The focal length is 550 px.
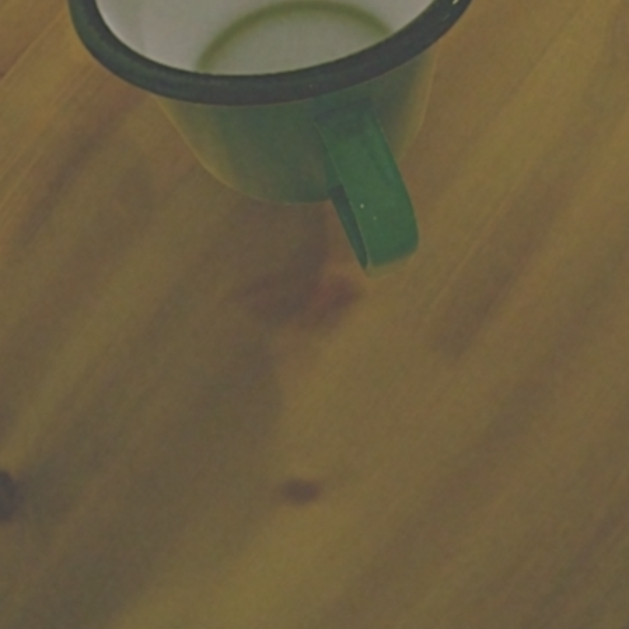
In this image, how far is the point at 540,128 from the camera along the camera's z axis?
0.739 ft

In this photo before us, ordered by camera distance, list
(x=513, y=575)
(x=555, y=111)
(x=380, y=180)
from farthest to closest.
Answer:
(x=555, y=111), (x=513, y=575), (x=380, y=180)

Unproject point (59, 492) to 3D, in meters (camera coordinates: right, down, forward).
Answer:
(-0.118, 0.080, 0.223)

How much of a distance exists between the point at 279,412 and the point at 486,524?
0.324ft

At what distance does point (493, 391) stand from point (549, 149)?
112mm

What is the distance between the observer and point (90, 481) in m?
0.223

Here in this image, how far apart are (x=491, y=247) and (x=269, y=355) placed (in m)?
0.103

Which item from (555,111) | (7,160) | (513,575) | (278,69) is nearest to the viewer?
(278,69)

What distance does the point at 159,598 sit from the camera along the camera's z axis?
21.4cm

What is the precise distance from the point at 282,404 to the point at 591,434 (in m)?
0.133

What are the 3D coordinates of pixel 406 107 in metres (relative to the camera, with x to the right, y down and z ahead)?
(0.022, -0.051, 0.127)

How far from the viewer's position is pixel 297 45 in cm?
17.3

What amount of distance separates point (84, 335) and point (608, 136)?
0.848 feet

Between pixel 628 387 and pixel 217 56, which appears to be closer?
pixel 217 56

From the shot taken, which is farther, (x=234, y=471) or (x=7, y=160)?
(x=7, y=160)

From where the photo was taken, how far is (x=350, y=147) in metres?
0.109

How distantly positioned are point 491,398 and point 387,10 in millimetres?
153

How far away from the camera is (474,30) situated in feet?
0.767

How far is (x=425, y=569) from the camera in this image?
20.7 cm

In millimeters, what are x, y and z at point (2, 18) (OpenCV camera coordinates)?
(-188, -182, 260)

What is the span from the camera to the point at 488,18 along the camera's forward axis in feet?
0.768

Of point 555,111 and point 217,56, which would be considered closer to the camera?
point 217,56

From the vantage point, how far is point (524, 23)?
0.763 ft
